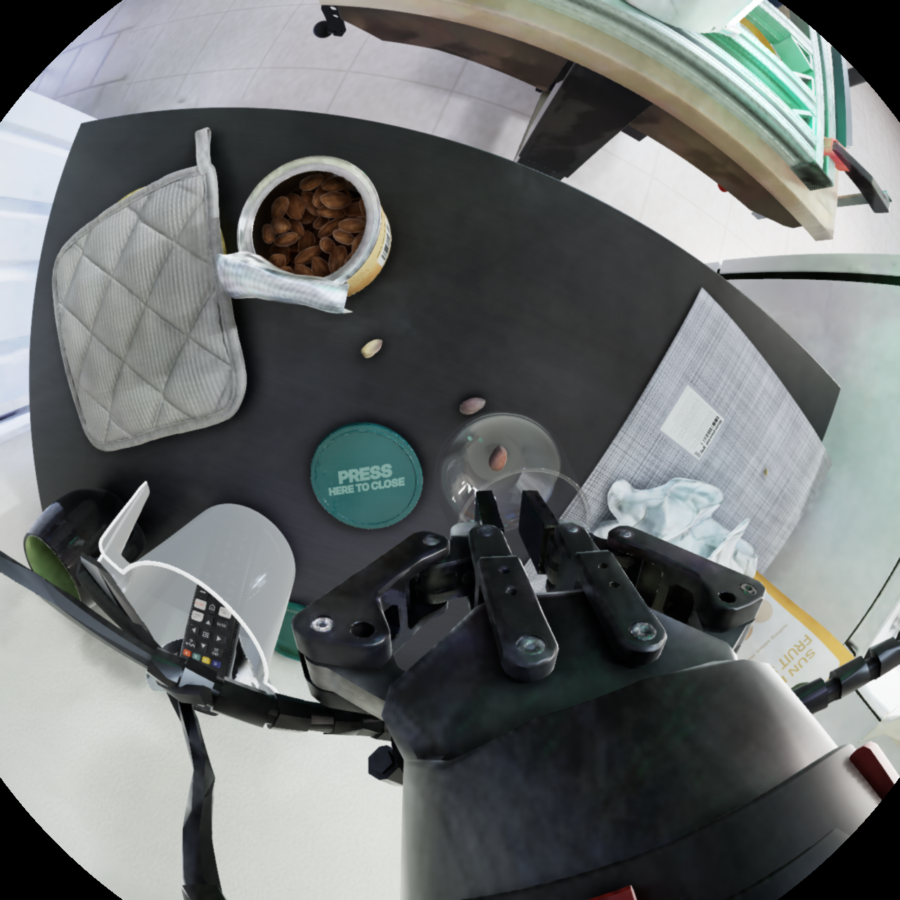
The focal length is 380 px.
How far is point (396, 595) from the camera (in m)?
0.10
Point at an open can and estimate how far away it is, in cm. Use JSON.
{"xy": [331, 295], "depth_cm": 18.0}
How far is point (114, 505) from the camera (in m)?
0.27
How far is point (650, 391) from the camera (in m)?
0.28
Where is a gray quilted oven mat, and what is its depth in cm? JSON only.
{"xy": [138, 355], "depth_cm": 22.7}
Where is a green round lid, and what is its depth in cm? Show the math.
Pixel: (362, 460)
Edges: (310, 475), (422, 475)
Size in pixels = 422 - 310 = 112 px
True size ≈ 8.7 cm
Depth = focal length * true size / size in pixels = 380 * 8.7 / 112 = 29.5 cm
